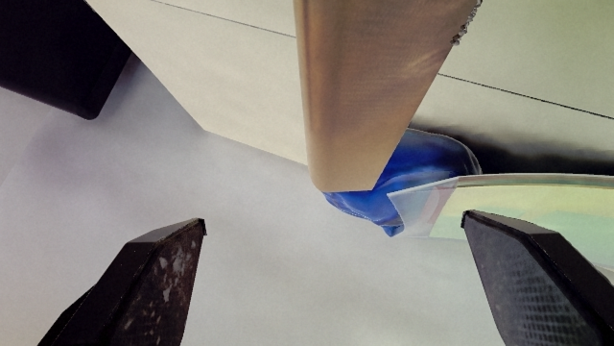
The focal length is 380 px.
Input: Point <318, 209> or point <487, 288>, farther from camera?
Output: point <318, 209>
Input: Depth reading at point <415, 115>? (in millimeters)
Output: 403
Input: the depth at point <327, 238>? (in millimeters)
Output: 703
Input: Which of point <262, 135> and point <590, 149> is at the front, depth-wise?
Output: point <590, 149>
Input: How far is point <429, 309> from me, looking through this camera? (in millimeters)
Output: 640
